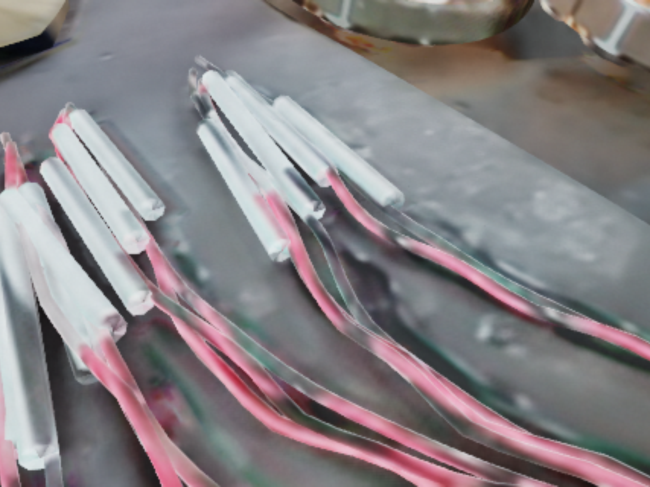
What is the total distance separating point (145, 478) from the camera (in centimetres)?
9.9

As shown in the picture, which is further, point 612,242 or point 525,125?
point 525,125

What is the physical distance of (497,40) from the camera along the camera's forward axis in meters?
0.298

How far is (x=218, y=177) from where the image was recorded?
15.8 centimetres

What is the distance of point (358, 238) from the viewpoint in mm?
141

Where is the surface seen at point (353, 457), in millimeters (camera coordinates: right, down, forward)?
(4, 31, 102)

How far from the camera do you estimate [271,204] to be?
0.471ft

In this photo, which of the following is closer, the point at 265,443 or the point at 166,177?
the point at 265,443

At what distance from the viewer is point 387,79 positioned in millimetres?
197

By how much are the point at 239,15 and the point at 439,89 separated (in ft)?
0.263

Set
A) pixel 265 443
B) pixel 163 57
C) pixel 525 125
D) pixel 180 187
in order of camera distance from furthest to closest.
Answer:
pixel 525 125 > pixel 163 57 > pixel 180 187 > pixel 265 443

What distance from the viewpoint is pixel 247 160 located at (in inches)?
6.11

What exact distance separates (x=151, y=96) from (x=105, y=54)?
33mm

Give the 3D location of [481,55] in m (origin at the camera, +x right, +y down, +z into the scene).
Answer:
(0.064, -0.077, 0.286)

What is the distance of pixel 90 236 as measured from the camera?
130mm

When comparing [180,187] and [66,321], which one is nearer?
[66,321]

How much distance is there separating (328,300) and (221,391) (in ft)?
0.078

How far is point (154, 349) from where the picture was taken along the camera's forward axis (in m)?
0.117

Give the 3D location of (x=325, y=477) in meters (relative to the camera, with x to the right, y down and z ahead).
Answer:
(0.000, 0.033, 0.099)

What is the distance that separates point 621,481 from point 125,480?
6.7 cm

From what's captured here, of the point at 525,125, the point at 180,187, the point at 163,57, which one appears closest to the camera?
the point at 180,187

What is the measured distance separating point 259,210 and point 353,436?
0.056 metres

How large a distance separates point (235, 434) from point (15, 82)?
13.7 centimetres
